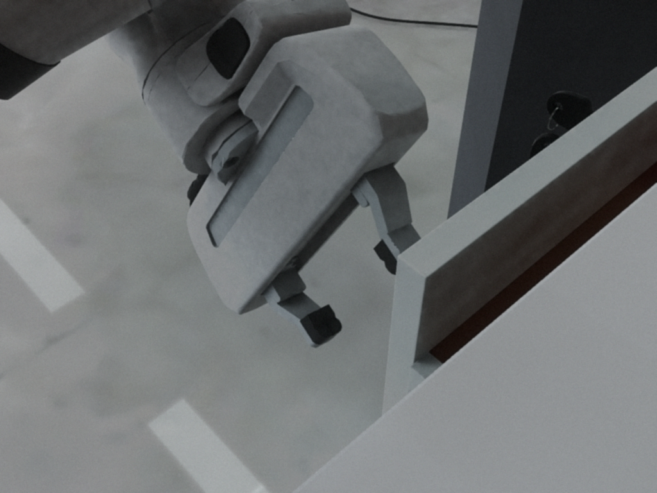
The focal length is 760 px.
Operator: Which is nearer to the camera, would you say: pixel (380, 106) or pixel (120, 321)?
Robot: pixel (380, 106)
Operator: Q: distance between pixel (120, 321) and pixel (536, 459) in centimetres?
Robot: approx. 99 centimeters
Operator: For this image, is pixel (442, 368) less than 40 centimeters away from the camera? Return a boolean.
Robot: true
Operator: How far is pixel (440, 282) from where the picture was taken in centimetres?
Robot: approx. 30 centimeters
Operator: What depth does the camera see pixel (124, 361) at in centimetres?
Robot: approx. 102 centimeters
